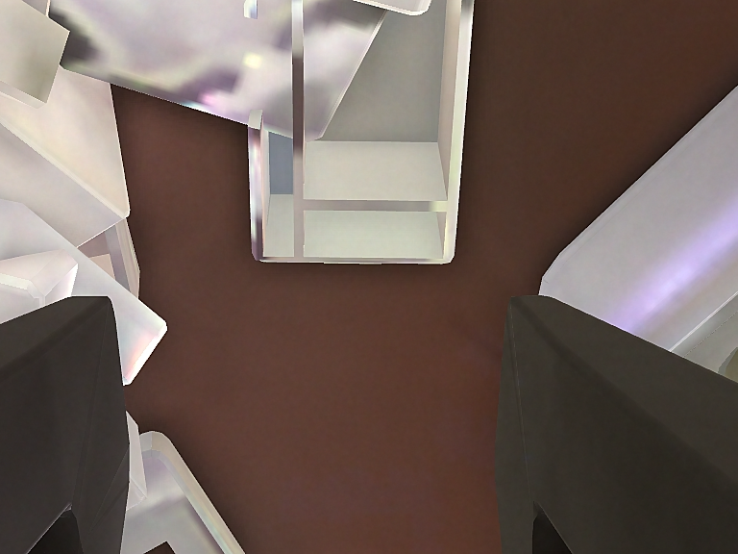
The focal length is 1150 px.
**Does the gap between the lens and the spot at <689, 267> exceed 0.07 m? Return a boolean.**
true

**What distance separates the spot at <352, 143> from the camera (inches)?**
roughly 4.1 in

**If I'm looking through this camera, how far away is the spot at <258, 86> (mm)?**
roughly 92 mm

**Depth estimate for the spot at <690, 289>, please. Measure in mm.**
roughly 96 mm

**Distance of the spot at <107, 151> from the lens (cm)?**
roughly 9.0 cm

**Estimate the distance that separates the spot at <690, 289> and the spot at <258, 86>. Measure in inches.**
roughly 1.5 in

